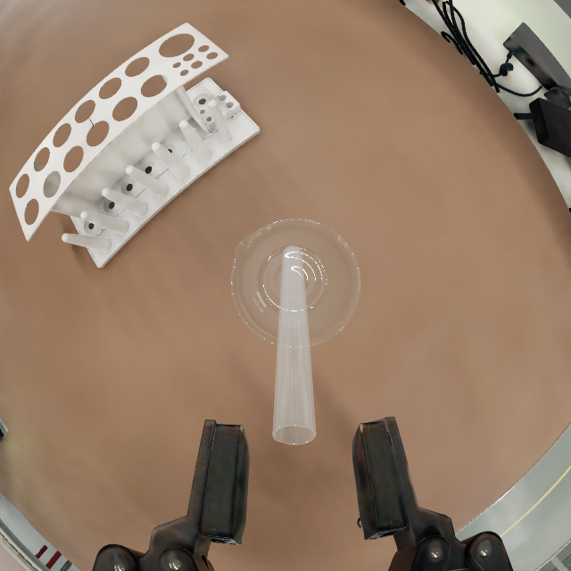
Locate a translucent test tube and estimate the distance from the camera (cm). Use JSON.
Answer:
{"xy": [299, 398], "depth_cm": 11.3}

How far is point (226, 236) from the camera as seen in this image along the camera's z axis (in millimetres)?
265

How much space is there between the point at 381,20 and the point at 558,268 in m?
0.41

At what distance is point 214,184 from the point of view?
0.26 m

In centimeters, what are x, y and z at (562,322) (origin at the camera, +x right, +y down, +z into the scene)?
(39.3, 5.3, 26.4)

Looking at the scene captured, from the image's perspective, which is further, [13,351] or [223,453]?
[13,351]

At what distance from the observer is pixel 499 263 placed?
0.26 metres

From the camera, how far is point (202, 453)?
0.294 ft

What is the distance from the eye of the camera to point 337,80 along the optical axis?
25.7cm

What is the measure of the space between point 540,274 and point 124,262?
49.8 cm

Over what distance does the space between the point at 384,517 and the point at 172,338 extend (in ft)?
0.82

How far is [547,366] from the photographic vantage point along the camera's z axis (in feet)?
0.88

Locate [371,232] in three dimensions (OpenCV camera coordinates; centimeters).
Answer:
(8.3, -5.1, 26.3)

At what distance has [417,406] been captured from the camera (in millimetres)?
269

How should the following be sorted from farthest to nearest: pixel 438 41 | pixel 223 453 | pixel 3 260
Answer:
pixel 3 260 → pixel 438 41 → pixel 223 453

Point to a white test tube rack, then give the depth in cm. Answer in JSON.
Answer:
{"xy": [211, 126], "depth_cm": 24.8}

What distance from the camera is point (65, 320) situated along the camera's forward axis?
0.885 ft

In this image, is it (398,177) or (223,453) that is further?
(398,177)

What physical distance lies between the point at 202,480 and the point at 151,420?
244mm
